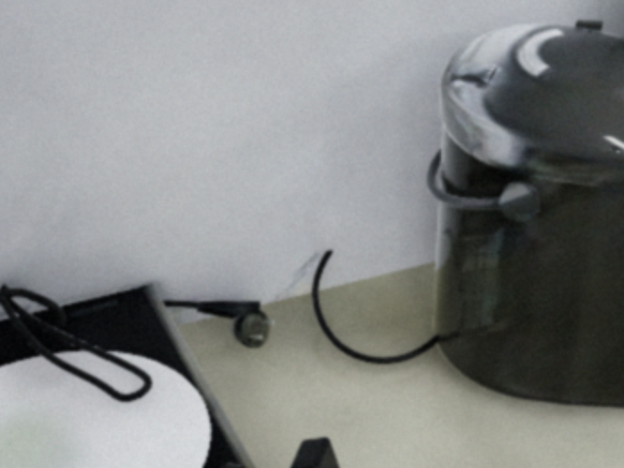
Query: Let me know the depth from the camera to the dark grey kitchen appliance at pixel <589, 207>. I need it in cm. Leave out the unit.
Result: 107.8
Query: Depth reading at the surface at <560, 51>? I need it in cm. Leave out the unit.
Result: 111.0
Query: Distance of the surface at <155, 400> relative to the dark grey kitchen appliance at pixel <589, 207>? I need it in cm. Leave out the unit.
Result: 38.4
